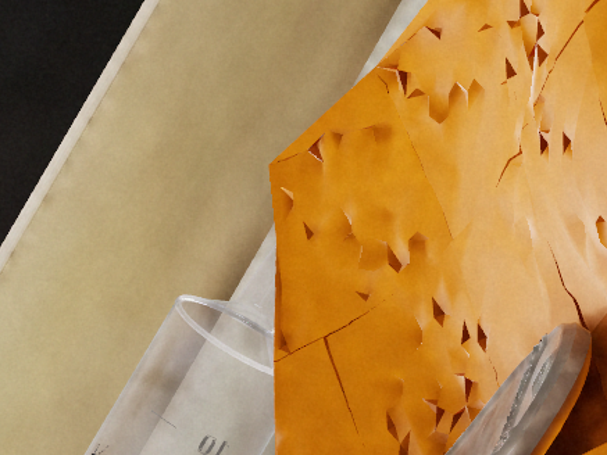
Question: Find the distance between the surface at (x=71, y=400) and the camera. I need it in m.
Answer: 1.018m.

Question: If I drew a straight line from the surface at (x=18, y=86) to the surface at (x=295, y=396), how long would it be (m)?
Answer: 0.397m.

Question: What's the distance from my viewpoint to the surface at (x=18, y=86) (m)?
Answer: 1.361m.

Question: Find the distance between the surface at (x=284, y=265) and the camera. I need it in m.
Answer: 0.981m.

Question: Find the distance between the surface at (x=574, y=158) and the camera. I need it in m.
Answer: 0.895m.

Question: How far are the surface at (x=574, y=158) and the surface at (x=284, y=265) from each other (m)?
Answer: 0.100m.

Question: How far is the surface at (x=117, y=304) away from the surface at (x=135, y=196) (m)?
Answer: 0.021m.

